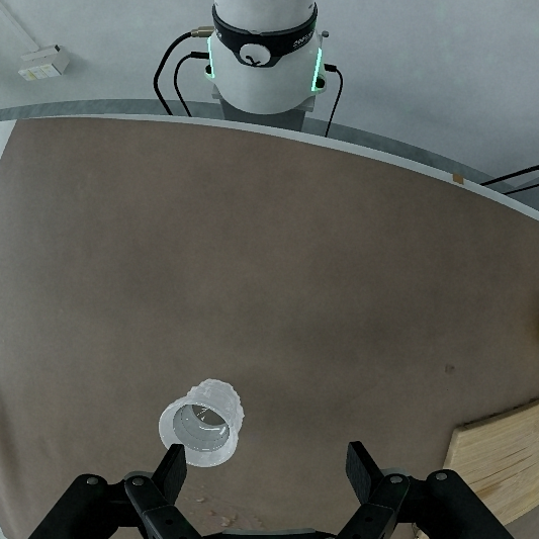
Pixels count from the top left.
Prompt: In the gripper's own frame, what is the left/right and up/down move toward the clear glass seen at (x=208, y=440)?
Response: 4.3 centimetres to the left, 2.8 centimetres down

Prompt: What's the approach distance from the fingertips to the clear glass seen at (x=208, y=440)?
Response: 5.5 centimetres

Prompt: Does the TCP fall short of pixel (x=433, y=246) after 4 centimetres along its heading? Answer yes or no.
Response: Yes

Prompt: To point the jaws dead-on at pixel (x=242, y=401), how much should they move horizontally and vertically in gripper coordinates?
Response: 2.0 centimetres to the left, 1.0 centimetres down

